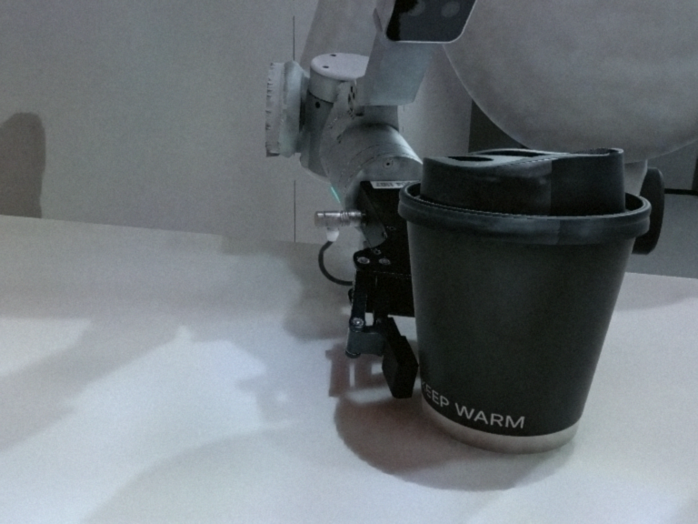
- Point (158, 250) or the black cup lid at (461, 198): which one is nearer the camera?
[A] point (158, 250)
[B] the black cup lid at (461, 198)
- B
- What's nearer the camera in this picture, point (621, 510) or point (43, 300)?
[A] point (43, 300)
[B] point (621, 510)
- B
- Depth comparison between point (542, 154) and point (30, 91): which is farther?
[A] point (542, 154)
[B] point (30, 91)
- B
